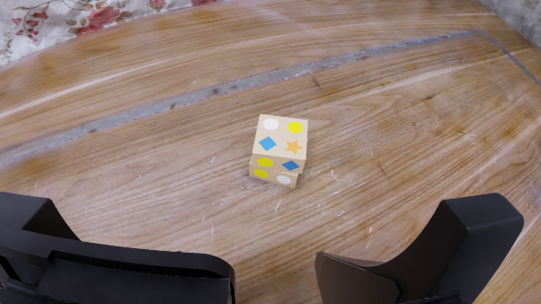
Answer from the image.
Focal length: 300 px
The horizontal offset in the image from the tool tip to pixel (x=118, y=196) is 6 in to the left.
The forward distance from the fingertips along the gripper's axis to the puzzle cube is 5 in.
Relative to the jaws, the side-to-side position of pixel (x=344, y=211) is 4 in to the right.
Measured from the fingertips, pixel (x=238, y=152) is 7 in away.
